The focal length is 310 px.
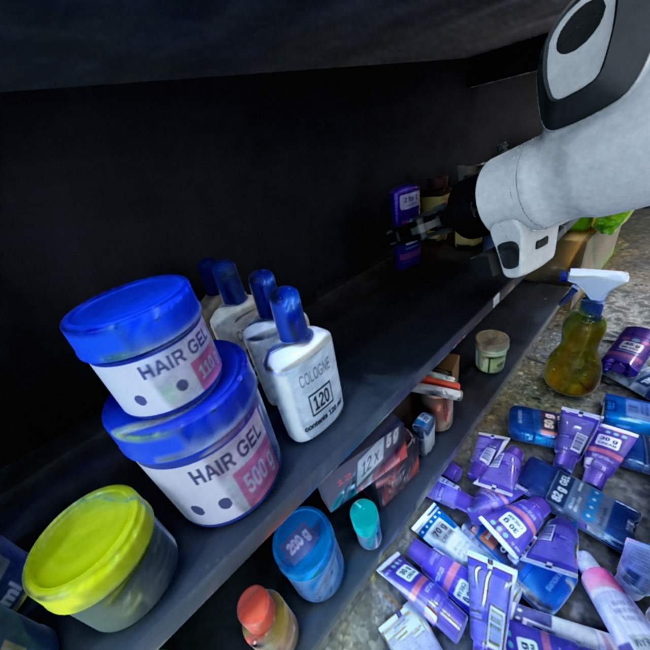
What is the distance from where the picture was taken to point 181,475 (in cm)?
17.2

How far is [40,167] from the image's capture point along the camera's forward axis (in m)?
0.260

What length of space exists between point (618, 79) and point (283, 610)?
49.7 cm

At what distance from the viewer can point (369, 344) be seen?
0.360m

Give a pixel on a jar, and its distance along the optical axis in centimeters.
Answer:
[106,560], 14.8 centimeters

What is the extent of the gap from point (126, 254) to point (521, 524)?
531mm

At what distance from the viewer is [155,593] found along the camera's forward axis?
176 millimetres

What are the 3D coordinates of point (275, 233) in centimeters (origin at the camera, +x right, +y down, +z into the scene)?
(-6.9, -12.7, 43.1)

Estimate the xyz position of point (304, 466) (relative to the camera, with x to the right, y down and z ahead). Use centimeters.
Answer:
(-1.5, 10.9, 23.8)

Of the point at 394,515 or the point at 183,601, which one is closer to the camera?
the point at 183,601

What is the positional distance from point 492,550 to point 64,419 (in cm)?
49.5

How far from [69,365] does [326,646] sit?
407 millimetres

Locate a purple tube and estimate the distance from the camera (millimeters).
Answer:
[495,595], 315 millimeters

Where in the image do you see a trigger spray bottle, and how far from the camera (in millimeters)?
(565, 362), 518 millimeters

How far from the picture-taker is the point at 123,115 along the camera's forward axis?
287mm

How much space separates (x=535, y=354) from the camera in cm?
64.5

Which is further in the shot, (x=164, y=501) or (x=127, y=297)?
(x=164, y=501)

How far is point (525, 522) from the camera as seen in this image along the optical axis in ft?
1.190

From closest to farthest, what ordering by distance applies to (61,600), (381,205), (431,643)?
(61,600), (431,643), (381,205)

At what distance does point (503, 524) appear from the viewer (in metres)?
0.362
